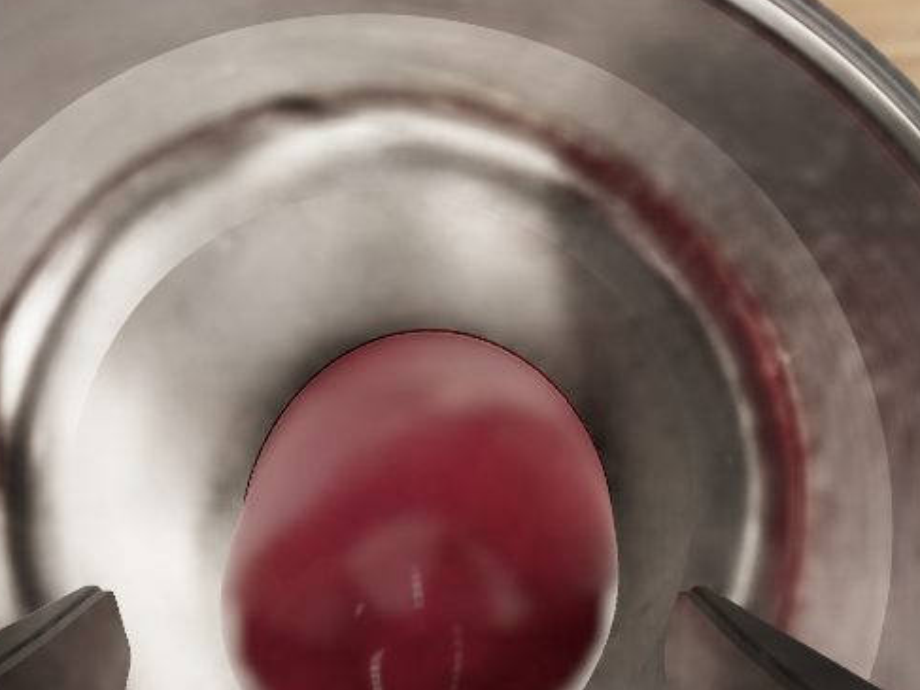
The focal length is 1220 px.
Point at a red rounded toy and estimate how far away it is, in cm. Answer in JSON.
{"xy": [369, 630], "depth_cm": 9.0}
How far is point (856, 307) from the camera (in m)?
0.113
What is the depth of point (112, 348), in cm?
13.2
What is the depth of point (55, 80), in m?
0.109
